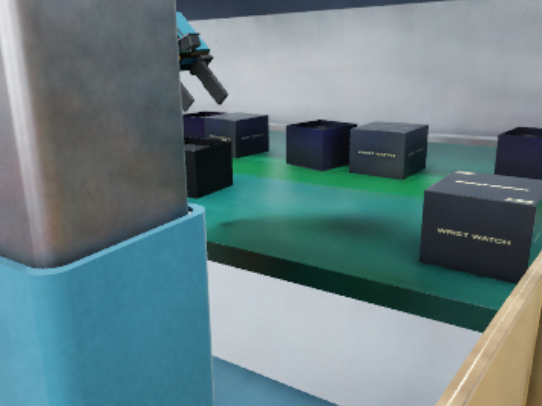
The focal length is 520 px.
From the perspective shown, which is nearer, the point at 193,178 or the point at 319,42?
the point at 193,178

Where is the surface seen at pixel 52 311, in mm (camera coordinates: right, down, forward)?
(-117, 58, 272)

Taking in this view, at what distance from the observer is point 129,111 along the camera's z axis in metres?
0.304

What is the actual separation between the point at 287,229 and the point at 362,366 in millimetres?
895

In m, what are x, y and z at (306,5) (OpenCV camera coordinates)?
(0.079, -0.443, 1.187)

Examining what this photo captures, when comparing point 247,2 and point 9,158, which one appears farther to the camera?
point 247,2

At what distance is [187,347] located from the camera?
0.372 metres

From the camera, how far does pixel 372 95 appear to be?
3.910 ft

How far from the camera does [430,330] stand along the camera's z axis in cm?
126.4

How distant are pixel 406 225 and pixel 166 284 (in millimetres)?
364

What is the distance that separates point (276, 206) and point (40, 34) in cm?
48.3

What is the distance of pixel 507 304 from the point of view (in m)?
0.275

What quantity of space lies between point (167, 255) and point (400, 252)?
0.291 metres

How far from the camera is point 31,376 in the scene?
293mm

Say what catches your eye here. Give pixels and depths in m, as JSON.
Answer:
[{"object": "black box", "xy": [499, 216], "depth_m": 0.472}, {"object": "dark navy box", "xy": [400, 149], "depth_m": 0.817}]

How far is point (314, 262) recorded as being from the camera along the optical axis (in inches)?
20.67

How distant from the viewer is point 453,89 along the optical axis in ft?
3.612

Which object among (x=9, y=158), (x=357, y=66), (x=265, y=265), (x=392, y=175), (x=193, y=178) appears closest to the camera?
(x=9, y=158)
